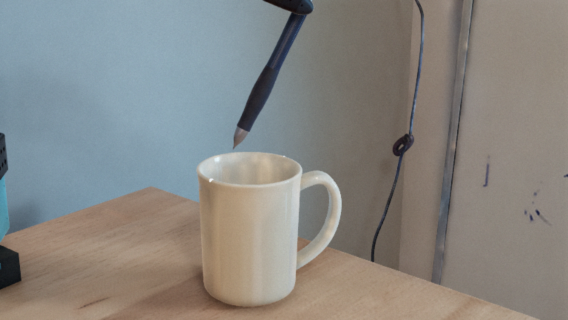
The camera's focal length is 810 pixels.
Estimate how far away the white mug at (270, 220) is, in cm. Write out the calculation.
Physical span ~ 11.6 cm
Endpoints: (266, 152), (276, 301)
Apparent span = sqrt((276 - 266)**2 + (301 - 152)**2) = 149 px
Distance from the camera = focal length * physical span / apparent span = 810 * 11.6 / 149 = 63.1 cm
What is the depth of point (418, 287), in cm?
63.7
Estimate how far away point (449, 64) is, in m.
1.383
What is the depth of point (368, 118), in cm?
136.4
